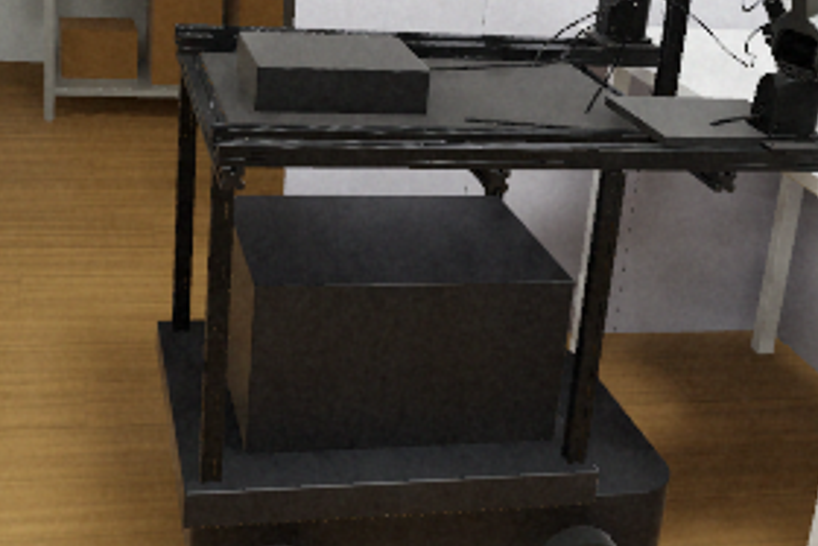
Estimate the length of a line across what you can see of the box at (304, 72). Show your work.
Actual size ≈ 30.6 cm
Edges: (237, 72), (429, 72)
Apparent size = 429 − 237 = 192 px
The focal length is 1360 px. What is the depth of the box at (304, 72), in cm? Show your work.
Distance from the camera = focal length × actual size ÷ apparent size = 1360 × 30.6 ÷ 192 = 216.8 cm
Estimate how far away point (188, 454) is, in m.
2.065
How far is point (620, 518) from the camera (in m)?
2.191
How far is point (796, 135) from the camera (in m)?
1.965
